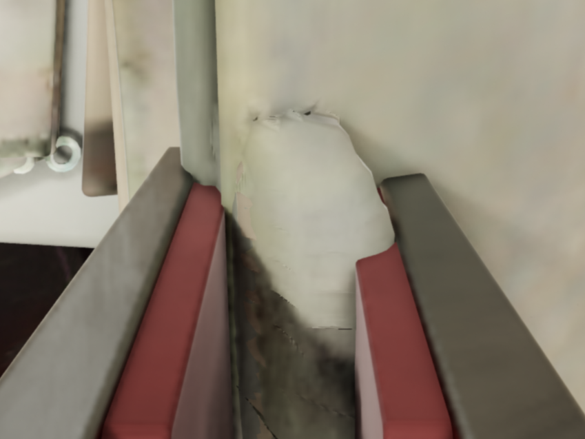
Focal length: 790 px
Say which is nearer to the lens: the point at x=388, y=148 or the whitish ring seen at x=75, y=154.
The point at x=388, y=148
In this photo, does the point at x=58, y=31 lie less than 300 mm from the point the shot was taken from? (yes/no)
Yes
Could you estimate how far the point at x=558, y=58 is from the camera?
6.6 cm
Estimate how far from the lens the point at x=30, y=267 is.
48.9 cm
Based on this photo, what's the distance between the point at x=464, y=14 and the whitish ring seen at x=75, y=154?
23.9 cm
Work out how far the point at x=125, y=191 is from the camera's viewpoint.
14.5 cm
